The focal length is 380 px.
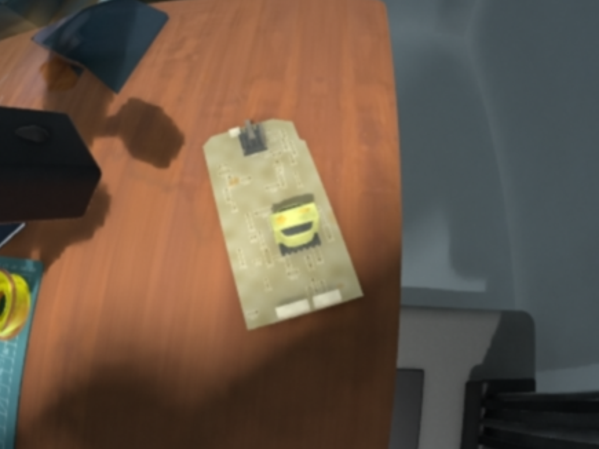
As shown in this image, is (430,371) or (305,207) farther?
(430,371)

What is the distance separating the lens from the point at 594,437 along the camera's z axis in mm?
269

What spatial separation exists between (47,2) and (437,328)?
1037mm

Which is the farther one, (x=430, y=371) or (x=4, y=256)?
(x=430, y=371)

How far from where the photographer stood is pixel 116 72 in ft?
0.940

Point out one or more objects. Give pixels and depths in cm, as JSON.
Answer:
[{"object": "yellow spool", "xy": [13, 291], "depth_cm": 19.1}, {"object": "beige circuit board", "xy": [305, 254], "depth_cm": 21.4}, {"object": "dark navy plastic bag", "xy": [110, 47], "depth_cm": 29.8}]

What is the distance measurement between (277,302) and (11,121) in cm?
15.6

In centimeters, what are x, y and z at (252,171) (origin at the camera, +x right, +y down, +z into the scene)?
(-3.0, -3.4, 23.7)

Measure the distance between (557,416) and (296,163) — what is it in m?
0.457

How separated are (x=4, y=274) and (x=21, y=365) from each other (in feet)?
0.205

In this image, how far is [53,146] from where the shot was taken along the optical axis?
0.102 m

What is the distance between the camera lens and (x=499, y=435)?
49.9 cm

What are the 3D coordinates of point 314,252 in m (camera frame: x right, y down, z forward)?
(0.009, 0.016, 0.214)

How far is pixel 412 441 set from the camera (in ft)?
2.030

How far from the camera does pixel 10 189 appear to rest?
0.086 metres

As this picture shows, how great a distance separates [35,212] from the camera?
0.324 ft

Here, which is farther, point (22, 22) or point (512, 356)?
point (512, 356)

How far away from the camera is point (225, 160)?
242 millimetres
